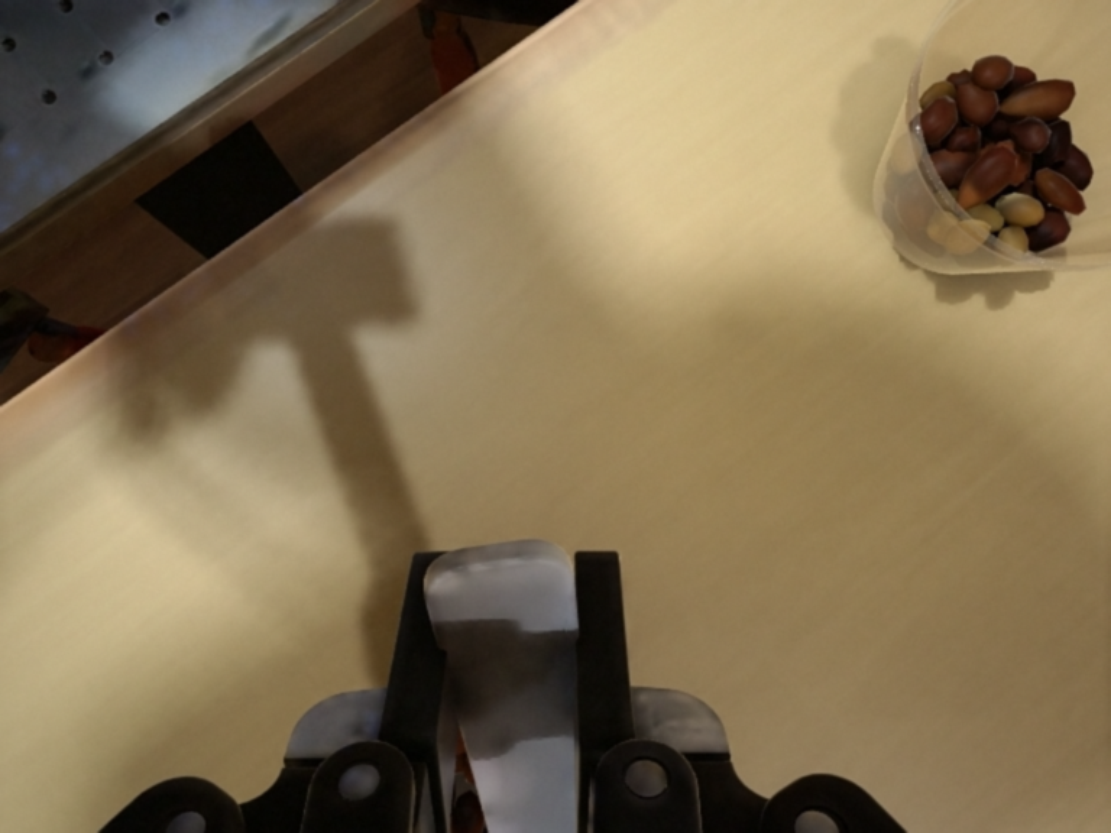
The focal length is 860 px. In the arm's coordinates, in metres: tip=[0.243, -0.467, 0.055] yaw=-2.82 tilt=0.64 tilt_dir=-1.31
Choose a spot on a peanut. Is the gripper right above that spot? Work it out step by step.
Peanut: pixel (1011, 204)
Going straight down, the gripper lands at: (520, 550)
Offset right in the picture ≈ 0.151 m
Offset up in the picture ≈ 0.107 m
Picture right, in the arm's axes = (cos(yaw), sin(yaw)) = (cos(-2.82), sin(-2.82)) = (-0.949, -0.316)
Picture up, in the arm's axes = (-sin(yaw), cos(yaw)) = (0.316, -0.949)
Move = offset right · picture right + offset up · picture up = 0.151 · (-0.949, -0.316) + 0.107 · (0.316, -0.949) = (-0.109, -0.149) m
Goal = tip + move = (0.243, -0.467) + (-0.109, -0.149) = (0.134, -0.616) m
Length of the move = √((-0.109)² + (-0.149)²) = 0.185 m
Lined up (within 0.02 m)? 0.185 ≥ 0.02, so no
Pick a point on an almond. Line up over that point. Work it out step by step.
Almond: pixel (1062, 93)
Going straight down, the gripper lands at: (520, 550)
Offset right in the picture ≈ 0.163 m
Offset up in the picture ≈ 0.139 m
Picture right, in the arm's axes = (cos(yaw), sin(yaw)) = (cos(-2.82), sin(-2.82)) = (-0.949, -0.316)
Picture up, in the arm's axes = (-sin(yaw), cos(yaw)) = (0.316, -0.949)
Move = offset right · picture right + offset up · picture up = 0.163 · (-0.949, -0.316) + 0.139 · (0.316, -0.949) = (-0.111, -0.183) m
Goal = tip + move = (0.243, -0.467) + (-0.111, -0.183) = (0.132, -0.650) m
Length of the move = √((-0.111)² + (-0.183)²) = 0.214 m
Lined up before the move (within 0.02 m)? 0.214 ≥ 0.02, so no
